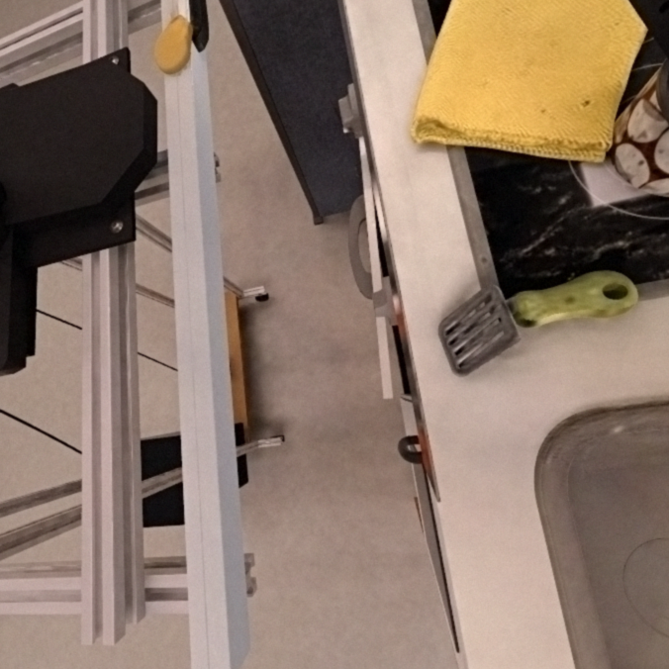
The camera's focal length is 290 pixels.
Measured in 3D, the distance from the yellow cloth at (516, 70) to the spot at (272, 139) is 42.5 in.
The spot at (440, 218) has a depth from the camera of 7.3 in.
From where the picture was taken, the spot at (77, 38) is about 10.5 in away.
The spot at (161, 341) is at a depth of 38.8 in.
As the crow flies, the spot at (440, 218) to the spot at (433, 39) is 4.9 in.
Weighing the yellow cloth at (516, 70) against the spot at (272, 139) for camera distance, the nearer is the yellow cloth at (516, 70).
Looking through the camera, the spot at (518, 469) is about 6.0 in away.
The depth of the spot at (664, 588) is 7.2 in.
